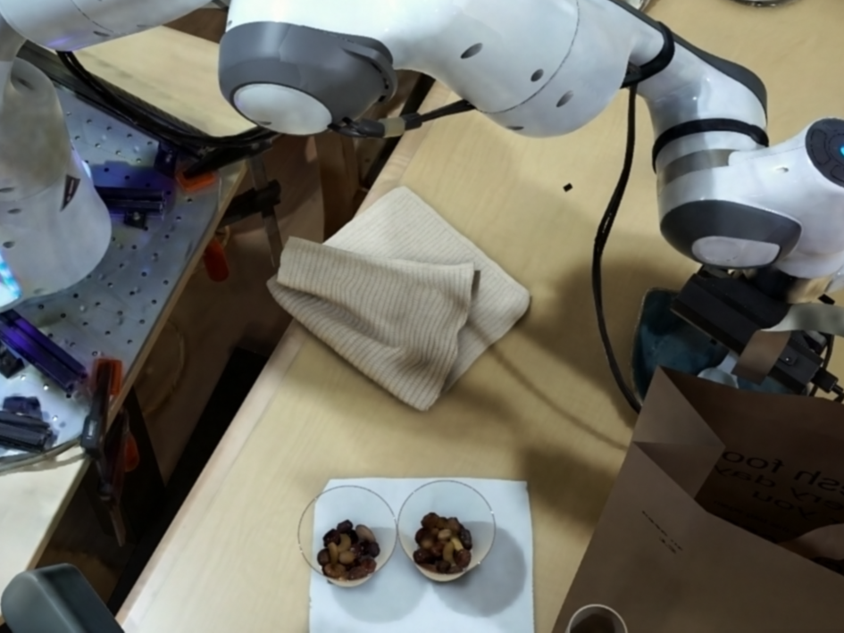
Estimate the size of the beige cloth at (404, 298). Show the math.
Real size ≈ 20.9 cm
Endpoints: (332, 236), (475, 359)
Size in the image = sqrt((475 - 332)^2 + (359 - 236)^2) = 189 px
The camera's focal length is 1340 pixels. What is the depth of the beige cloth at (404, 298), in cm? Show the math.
Distance = focal length * real size / size in the image = 1340 * 20.9 / 189 = 148.2 cm
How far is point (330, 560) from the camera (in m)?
1.226
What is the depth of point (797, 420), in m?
1.015
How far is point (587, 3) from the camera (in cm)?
95.6
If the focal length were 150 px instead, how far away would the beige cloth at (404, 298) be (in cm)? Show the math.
Distance = focal length * real size / size in the image = 150 * 20.9 / 189 = 16.6 cm
